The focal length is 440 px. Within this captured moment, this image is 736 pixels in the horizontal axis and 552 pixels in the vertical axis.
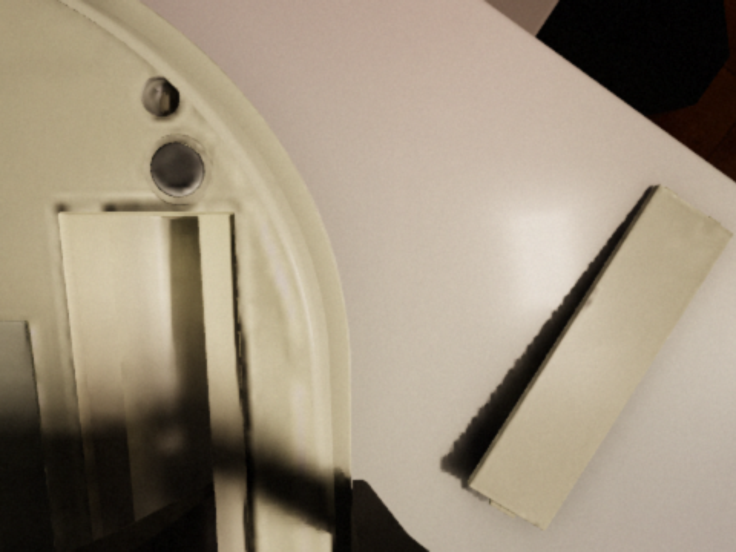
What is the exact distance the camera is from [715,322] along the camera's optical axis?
0.482 ft

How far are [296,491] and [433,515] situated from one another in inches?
3.52

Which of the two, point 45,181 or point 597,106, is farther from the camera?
point 597,106

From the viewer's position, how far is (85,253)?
76 millimetres

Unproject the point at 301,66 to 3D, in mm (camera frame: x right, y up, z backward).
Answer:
(-20, 63, -133)

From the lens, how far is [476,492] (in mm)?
152

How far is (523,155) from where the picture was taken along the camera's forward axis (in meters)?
0.138

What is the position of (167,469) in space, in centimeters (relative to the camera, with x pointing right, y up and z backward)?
(-4.5, -4.3, -9.7)

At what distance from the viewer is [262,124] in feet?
0.257

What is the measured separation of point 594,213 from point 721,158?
111.2 centimetres

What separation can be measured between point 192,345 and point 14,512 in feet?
0.152

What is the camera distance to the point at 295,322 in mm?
77

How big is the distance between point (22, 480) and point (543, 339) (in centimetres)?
14.1

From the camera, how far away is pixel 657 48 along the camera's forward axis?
0.713 metres

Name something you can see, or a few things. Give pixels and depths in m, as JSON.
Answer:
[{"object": "battery cover", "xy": [680, 235], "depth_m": 0.139}]

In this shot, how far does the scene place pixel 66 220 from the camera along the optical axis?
7.4 centimetres

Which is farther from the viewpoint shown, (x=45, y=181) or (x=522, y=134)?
(x=522, y=134)
